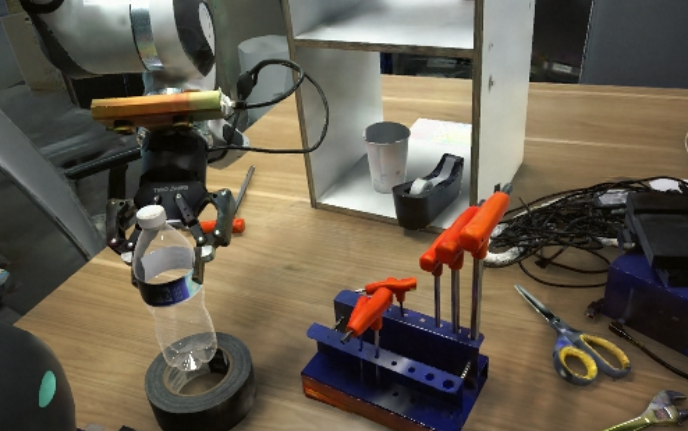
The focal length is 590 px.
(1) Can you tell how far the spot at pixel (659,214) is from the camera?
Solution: 76.7 centimeters.
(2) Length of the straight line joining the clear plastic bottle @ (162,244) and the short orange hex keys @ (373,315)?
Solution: 22.7 centimeters
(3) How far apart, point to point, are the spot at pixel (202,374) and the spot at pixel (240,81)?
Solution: My estimate is 37.6 centimeters.
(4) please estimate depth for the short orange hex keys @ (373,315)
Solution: It's roughly 61.3 centimeters from the lens.
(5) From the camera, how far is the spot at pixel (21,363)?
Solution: Depth: 19.4 centimeters.
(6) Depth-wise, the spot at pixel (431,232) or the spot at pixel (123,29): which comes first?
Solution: The spot at pixel (123,29) is nearer.
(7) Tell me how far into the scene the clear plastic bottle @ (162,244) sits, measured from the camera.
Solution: Around 59.3 centimeters.
